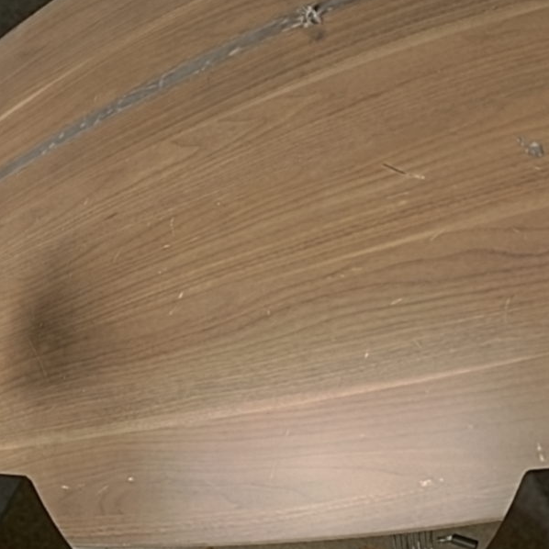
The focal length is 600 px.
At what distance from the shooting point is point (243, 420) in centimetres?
48.1

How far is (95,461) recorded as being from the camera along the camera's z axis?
21.55 inches

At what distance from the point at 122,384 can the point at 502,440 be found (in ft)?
1.141

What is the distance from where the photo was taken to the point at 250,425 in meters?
0.477

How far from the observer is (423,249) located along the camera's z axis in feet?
1.453

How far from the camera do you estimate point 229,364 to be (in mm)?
499

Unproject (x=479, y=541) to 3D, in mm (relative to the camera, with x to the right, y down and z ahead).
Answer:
(438, 565, 1131)

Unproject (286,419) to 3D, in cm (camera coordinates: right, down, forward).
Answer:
(1.0, 11.5, 46.3)

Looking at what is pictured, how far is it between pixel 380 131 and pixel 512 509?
458mm

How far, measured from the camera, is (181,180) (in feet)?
1.877

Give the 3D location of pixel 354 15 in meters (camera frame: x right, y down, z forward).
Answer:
(0.074, -0.245, 0.523)

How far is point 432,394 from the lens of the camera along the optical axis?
0.414 m

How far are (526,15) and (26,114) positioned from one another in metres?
0.616

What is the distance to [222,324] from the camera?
51.2 cm

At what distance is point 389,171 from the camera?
1.545 ft
